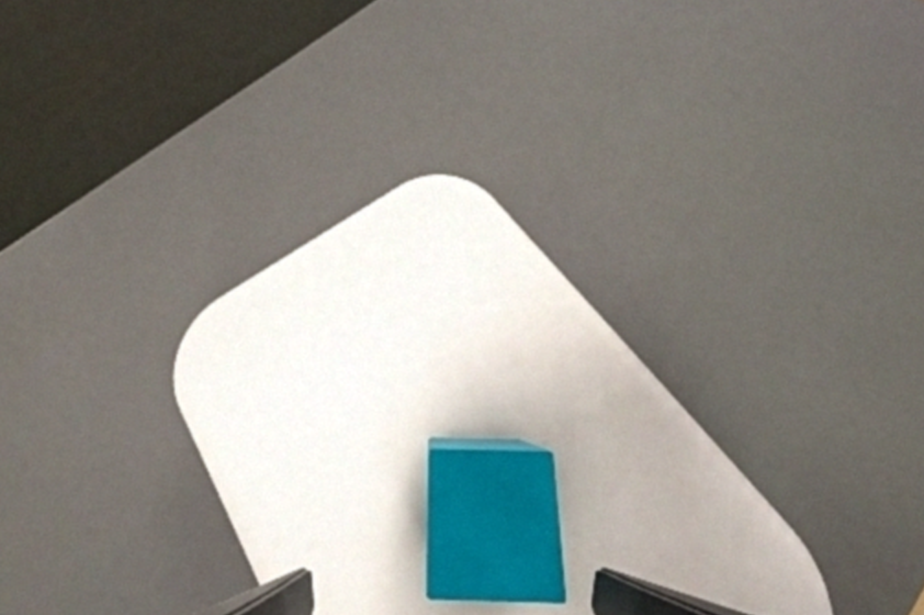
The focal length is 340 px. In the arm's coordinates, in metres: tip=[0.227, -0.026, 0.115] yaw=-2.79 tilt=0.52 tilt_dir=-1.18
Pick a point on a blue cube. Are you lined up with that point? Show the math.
Blue cube: at (467, 478)
Going straight down, the gripper lands at: (449, 553)
Offset right in the picture: about 0.006 m
Offset up in the picture: about 0.020 m
Picture right, in the arm's axes = (cos(yaw), sin(yaw)) = (cos(-2.79), sin(-2.79)) = (-0.939, -0.344)
Picture up, in the arm's axes = (-sin(yaw), cos(yaw)) = (0.344, -0.939)
Move = offset right * picture right + offset up * picture up = 0.006 * (-0.939, -0.344) + 0.020 * (0.344, -0.939) = (0.001, -0.021) m
Goal = tip + move = (0.227, -0.026) + (0.001, -0.021) = (0.228, -0.047) m
Distance to move = sqrt(0.001^2 + (-0.021)^2) = 0.021 m
Lined up (within 0.02 m)? 0.021 >= 0.02, so no
